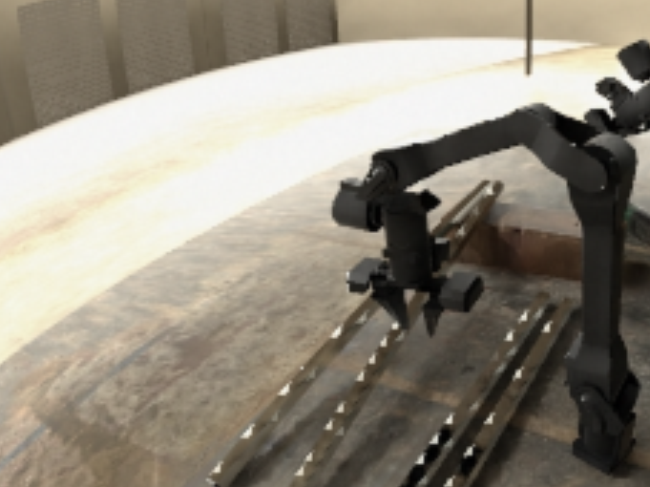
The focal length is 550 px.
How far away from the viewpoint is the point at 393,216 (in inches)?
26.63

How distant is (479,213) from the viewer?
1121mm

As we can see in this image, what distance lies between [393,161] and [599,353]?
32.4cm

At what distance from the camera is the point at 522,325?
888 mm

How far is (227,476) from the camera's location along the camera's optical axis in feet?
2.294

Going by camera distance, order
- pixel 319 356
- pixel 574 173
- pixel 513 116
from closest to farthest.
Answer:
1. pixel 574 173
2. pixel 513 116
3. pixel 319 356

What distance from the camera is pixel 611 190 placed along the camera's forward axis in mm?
464

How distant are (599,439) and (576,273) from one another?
521 mm

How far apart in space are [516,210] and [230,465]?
2.668ft

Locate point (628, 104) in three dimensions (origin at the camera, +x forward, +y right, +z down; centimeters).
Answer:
(87.9, 52.7, -27.6)

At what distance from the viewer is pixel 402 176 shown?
641mm

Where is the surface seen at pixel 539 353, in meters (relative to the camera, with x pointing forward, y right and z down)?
(0.806, 0.336, 0.171)

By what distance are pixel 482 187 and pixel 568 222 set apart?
0.728ft

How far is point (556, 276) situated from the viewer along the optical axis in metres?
1.061

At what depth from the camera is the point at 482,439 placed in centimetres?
66.2

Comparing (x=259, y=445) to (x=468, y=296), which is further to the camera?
(x=259, y=445)

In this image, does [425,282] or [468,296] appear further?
[425,282]
